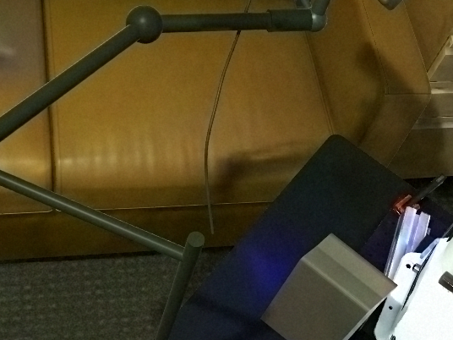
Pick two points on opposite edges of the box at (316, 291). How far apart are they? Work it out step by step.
Real span ≈ 10.9 cm
Endpoints: (291, 271), (359, 326)
Apparent span = sqrt((359 - 291)^2 + (326 - 271)^2) = 87 px
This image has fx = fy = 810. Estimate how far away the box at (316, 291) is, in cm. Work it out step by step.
Depth = focal length * real span / apparent span = 810 * 10.9 / 87 = 101.5 cm
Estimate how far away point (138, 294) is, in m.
1.97
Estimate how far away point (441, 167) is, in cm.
220.7
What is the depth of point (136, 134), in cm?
166.1
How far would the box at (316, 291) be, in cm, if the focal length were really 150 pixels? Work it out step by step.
Depth = focal length * real span / apparent span = 150 * 10.9 / 87 = 18.8 cm
